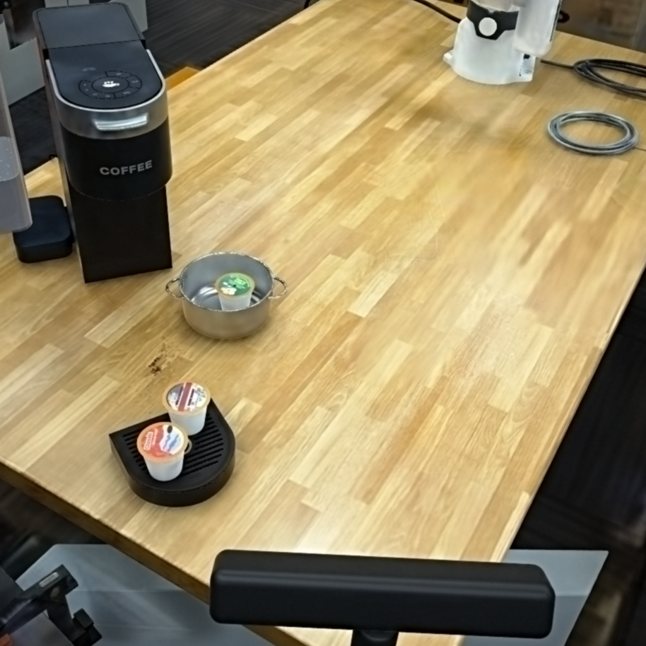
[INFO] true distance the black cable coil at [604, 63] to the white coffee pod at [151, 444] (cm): 135.3
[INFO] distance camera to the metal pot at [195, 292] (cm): 111.7
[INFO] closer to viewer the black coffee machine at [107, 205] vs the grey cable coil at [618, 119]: black coffee machine
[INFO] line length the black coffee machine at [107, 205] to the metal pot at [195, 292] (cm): 16.1
